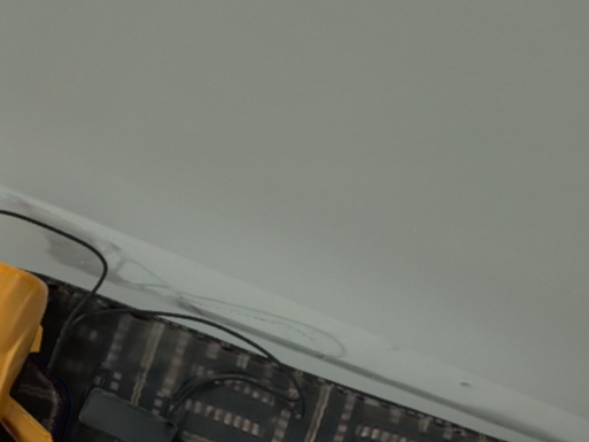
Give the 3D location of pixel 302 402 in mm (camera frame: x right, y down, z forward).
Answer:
(6, 131, 876)

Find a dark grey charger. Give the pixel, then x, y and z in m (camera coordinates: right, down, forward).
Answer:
(97, 410), at (-0.140, 0.135, 0.877)

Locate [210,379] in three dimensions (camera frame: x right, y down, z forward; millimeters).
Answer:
(-63, 119, 919)

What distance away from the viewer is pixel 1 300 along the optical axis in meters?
0.831

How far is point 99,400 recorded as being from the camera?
879 mm

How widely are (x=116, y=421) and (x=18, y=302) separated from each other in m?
0.113

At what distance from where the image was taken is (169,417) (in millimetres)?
900

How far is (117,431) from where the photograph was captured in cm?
87.7

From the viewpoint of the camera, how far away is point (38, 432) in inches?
33.46

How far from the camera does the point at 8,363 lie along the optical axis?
0.837 meters

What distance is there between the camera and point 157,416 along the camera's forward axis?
2.907 feet

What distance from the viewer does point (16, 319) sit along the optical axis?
32.97 inches
